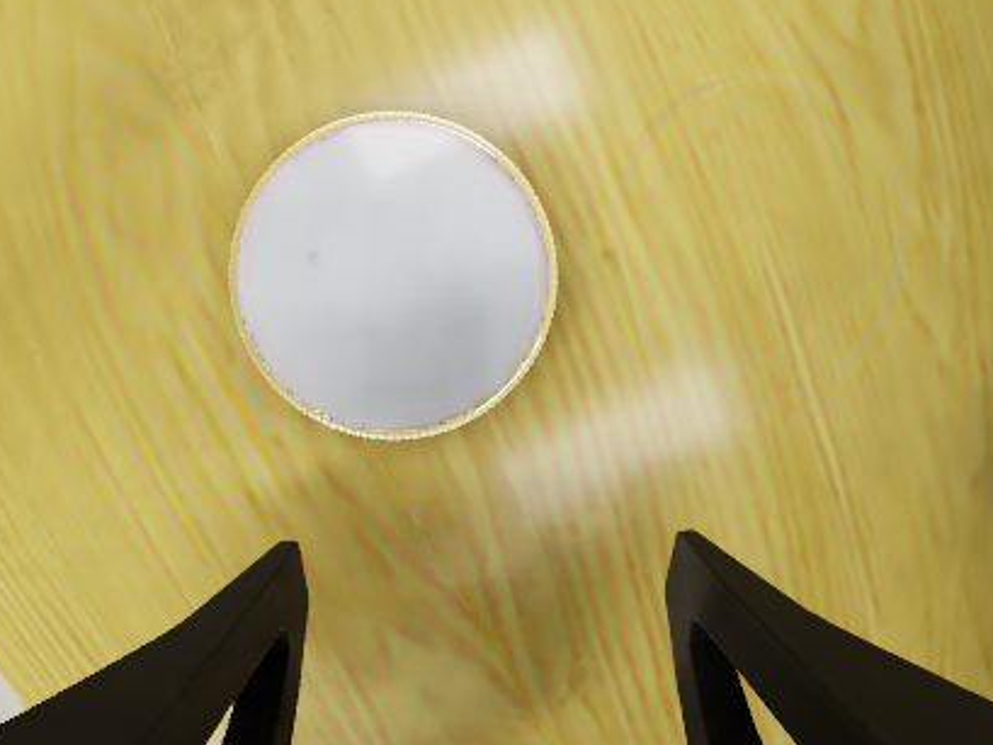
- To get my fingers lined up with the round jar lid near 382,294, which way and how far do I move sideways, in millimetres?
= 25 to the left
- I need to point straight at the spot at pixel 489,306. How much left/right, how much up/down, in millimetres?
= 2 to the right, then 8 up
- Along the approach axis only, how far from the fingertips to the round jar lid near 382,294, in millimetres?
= 87
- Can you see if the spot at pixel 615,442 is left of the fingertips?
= No.
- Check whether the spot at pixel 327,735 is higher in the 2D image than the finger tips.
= No.
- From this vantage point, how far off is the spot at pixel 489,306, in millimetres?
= 187
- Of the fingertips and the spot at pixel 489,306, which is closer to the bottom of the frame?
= The fingertips.
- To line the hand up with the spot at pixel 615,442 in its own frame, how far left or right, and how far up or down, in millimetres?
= 40 to the right, then 36 down
